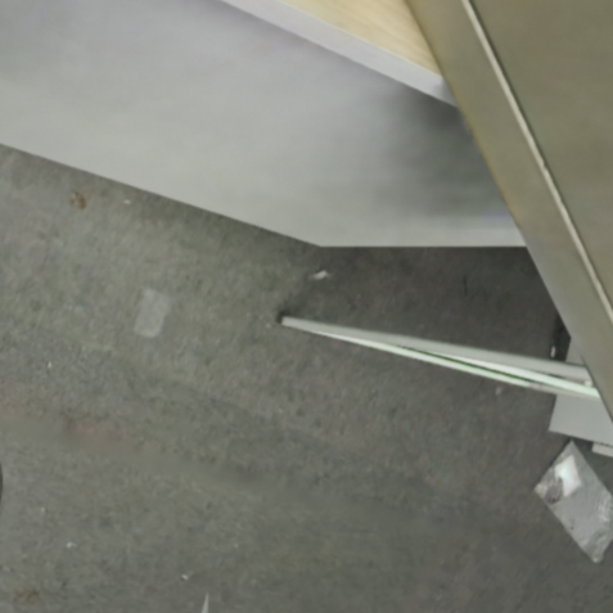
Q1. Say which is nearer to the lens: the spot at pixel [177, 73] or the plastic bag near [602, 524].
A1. the spot at pixel [177, 73]

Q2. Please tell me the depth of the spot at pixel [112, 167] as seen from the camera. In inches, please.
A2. 42.4 inches

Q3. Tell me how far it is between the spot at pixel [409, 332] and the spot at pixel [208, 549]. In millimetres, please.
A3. 478 millimetres

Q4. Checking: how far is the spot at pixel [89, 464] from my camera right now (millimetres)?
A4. 1288 millimetres

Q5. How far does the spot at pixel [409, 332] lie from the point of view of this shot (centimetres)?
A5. 153.7 centimetres

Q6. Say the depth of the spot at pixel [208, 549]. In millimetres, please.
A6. 1383 millimetres

